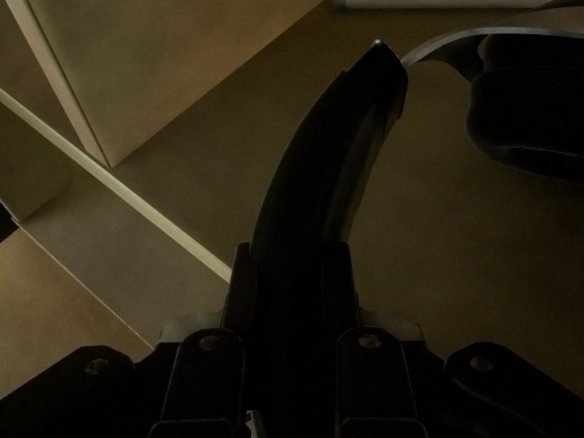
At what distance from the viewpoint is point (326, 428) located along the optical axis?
121 mm

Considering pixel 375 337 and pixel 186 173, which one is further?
pixel 186 173

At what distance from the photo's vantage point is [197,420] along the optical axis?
80mm

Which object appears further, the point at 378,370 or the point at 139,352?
the point at 139,352

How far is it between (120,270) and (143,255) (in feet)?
0.12

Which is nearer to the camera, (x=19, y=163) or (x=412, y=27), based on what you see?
(x=412, y=27)

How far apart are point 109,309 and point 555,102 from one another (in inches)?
26.48

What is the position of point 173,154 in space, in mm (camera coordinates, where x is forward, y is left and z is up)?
(256, 54, 29)

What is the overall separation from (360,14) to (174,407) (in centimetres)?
26.4

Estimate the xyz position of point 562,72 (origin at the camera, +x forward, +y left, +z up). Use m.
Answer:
(0.157, -0.076, 0.041)

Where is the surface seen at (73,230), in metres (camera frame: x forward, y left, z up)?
(0.786, 0.303, -0.016)

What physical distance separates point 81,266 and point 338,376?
0.72 m

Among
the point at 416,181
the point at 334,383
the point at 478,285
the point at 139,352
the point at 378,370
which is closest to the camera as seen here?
the point at 378,370

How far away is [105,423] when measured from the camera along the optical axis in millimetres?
93

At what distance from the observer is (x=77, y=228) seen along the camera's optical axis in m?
0.79

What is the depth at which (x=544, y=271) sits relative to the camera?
0.22m

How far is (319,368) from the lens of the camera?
0.415ft

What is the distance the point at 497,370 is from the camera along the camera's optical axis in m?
0.09

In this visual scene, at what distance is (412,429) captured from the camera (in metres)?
0.08

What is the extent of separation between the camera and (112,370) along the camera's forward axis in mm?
95

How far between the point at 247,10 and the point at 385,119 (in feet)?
0.45

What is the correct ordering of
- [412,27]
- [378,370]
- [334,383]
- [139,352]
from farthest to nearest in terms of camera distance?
[139,352]
[412,27]
[334,383]
[378,370]

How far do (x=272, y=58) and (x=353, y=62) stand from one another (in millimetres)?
42
